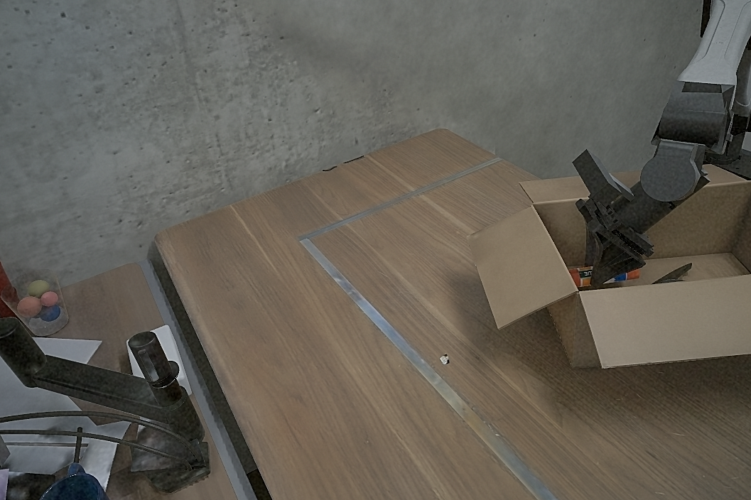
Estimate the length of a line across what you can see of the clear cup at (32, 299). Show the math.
Physical size ~ 12.3 cm
Edge pixels: (24, 273), (43, 335)
Apparent size = sqrt((43 - 24)**2 + (335 - 273)**2) = 65 px
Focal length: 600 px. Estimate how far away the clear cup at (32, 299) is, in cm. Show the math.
Depth = focal length * physical size / apparent size = 600 * 12.3 / 65 = 113.5 cm
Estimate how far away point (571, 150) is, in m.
1.714
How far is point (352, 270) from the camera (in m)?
1.062
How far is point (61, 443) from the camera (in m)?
0.910
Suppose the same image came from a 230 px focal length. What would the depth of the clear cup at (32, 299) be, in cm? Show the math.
Depth = focal length * physical size / apparent size = 230 * 12.3 / 65 = 43.5 cm
